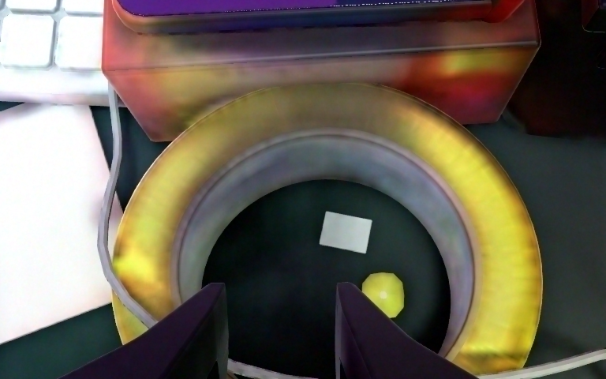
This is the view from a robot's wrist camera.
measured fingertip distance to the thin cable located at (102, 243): 3.0 inches
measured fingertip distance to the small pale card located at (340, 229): 3.9 inches
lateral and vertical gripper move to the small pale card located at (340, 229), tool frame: right by 0.6 inches, down by 1.4 inches
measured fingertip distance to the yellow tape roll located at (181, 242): 2.6 inches
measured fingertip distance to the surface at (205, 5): 3.5 inches
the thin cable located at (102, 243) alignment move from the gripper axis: left by 1.9 inches, down by 0.7 inches
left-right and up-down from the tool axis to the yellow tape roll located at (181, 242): left by 1.1 inches, down by 0.7 inches
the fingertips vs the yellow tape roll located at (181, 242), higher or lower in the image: lower
